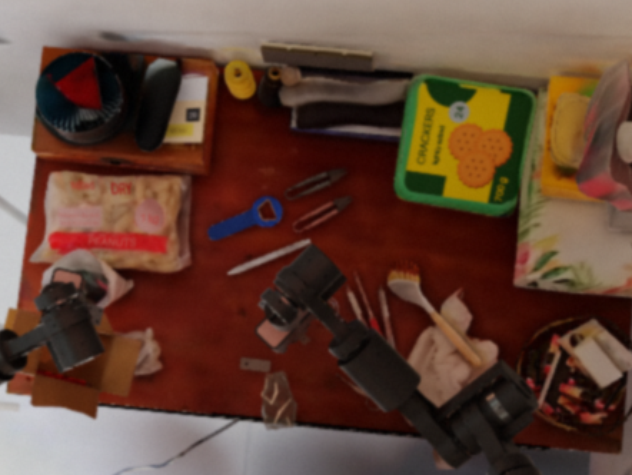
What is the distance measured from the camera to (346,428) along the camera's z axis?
3.037 meters

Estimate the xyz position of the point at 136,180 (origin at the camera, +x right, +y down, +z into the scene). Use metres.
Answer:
(-0.283, -0.089, 3.050)

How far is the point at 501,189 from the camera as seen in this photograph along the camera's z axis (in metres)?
2.969

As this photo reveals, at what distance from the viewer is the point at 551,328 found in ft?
9.982

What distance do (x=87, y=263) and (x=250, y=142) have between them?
0.329 metres

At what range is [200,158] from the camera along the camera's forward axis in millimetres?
3014

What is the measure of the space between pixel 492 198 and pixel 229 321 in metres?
0.463

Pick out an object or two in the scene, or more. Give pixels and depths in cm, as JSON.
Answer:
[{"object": "glasses case", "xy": [150, 136], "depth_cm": 297.4}, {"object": "clear plastic wrapper", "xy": [285, 411], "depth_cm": 302.9}]

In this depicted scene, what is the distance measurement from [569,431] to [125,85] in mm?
882

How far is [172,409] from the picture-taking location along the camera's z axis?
3056 millimetres

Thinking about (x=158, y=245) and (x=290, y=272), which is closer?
(x=290, y=272)

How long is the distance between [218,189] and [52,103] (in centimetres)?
31.3

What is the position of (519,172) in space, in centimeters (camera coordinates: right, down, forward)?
(31.4, -10.0, 296.9)

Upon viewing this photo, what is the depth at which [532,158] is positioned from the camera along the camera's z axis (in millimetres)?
2973

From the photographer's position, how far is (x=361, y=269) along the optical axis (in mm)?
3069

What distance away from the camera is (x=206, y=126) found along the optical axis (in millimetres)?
3021
